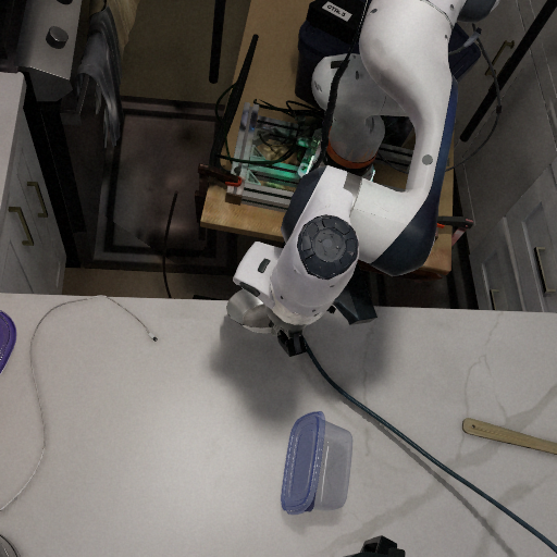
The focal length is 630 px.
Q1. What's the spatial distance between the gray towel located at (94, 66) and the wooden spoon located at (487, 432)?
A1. About 1.20 m apart.

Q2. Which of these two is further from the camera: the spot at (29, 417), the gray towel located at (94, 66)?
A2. The gray towel located at (94, 66) is further away.

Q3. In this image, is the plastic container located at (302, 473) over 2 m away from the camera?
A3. no

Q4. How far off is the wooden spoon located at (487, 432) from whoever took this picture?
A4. Roughly 1.13 m.

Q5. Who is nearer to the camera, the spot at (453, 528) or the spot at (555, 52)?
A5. The closer one is the spot at (453, 528).

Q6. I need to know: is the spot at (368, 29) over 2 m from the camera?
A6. no

